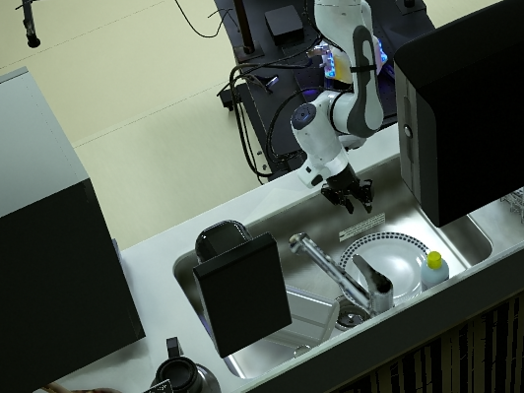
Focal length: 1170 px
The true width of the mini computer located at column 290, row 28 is 0.10 m.
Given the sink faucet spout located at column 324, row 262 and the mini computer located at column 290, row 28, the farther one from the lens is the mini computer.
